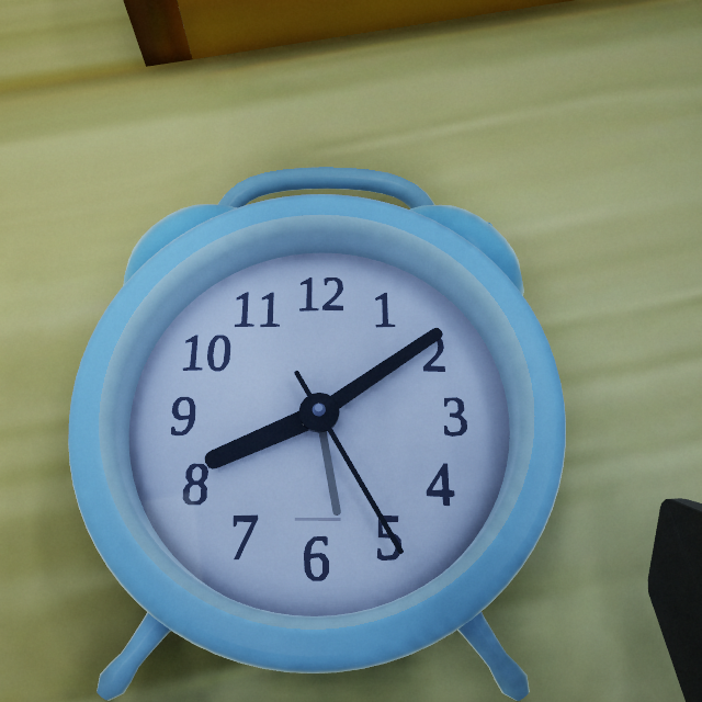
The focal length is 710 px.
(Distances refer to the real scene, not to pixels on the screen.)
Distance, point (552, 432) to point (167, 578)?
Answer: 6.6 centimeters
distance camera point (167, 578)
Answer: 11.0 centimeters
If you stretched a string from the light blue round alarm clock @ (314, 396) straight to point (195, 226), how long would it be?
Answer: 4.1 centimeters
